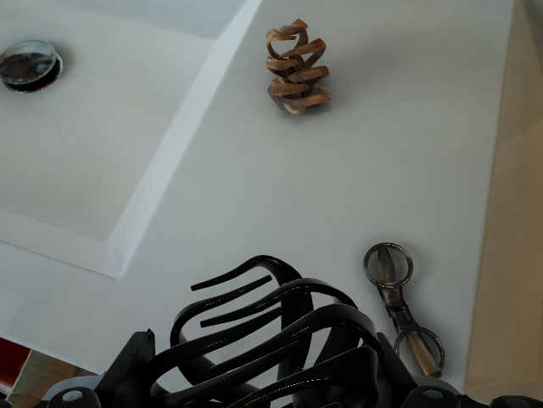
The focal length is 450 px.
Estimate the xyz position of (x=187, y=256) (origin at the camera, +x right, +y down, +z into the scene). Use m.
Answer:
(-0.049, 0.031, 0.267)

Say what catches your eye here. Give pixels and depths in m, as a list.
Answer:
- folding scissors (415, 337): 0.234 m
- brown hair clip (292, 96): 0.308 m

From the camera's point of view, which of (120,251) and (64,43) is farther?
(64,43)

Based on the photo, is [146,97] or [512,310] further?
[146,97]

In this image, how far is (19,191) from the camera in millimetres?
437

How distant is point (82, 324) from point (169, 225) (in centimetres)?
7.3

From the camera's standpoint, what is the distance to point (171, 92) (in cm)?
49.2

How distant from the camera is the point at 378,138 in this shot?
302 millimetres

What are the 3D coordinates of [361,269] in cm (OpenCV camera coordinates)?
(5.1, 3.8, 26.0)

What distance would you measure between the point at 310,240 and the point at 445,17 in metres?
0.220

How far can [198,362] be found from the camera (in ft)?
0.539

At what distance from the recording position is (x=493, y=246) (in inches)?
10.94

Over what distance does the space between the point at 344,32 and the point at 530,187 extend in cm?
19.3

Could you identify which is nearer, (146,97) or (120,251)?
(120,251)

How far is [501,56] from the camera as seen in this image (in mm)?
333

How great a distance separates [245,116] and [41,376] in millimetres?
321

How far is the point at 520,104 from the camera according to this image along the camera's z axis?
353 millimetres

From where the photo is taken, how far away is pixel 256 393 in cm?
11.1
